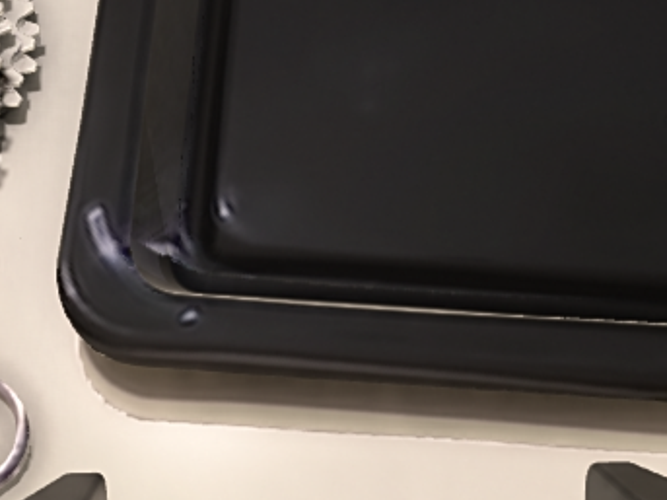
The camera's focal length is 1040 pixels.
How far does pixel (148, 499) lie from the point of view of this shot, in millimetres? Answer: 294 mm
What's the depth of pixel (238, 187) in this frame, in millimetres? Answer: 321 mm
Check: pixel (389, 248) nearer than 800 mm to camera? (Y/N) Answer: Y
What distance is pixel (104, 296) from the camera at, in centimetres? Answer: 27.8 cm
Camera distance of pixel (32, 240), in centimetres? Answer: 31.7 cm
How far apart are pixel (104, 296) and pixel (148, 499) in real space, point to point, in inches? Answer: 2.4 in
